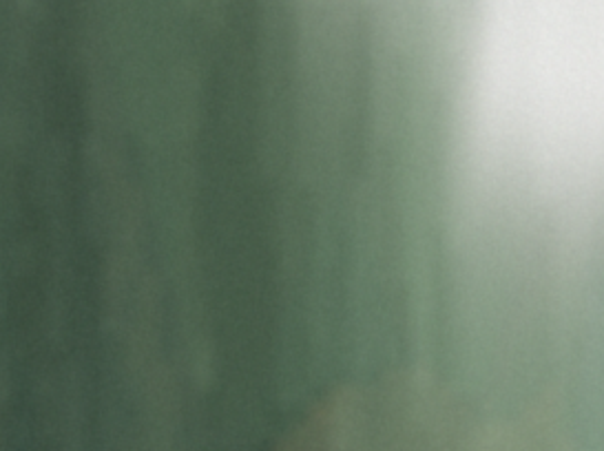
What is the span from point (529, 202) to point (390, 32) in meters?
0.019

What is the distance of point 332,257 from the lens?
100 mm

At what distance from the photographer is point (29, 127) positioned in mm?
83

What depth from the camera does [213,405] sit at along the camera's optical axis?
0.103 m

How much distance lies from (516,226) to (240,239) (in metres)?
0.023

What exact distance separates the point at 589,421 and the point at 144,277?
4.2 cm

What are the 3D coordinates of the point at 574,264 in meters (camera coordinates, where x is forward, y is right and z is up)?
(0.099, 0.023, -0.003)

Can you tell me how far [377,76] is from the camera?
0.305ft

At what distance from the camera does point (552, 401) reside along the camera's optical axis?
10.5cm

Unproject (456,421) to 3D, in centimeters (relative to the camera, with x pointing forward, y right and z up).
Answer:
(10.9, 1.5, -1.8)

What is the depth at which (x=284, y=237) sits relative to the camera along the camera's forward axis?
0.098m

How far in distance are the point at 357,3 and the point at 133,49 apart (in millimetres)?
18

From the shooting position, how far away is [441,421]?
0.109 meters

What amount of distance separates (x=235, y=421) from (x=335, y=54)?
0.115 ft

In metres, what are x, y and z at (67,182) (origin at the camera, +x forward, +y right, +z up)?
(0.087, -0.017, 0.003)

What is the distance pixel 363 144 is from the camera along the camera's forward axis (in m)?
0.096

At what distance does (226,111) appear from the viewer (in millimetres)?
91
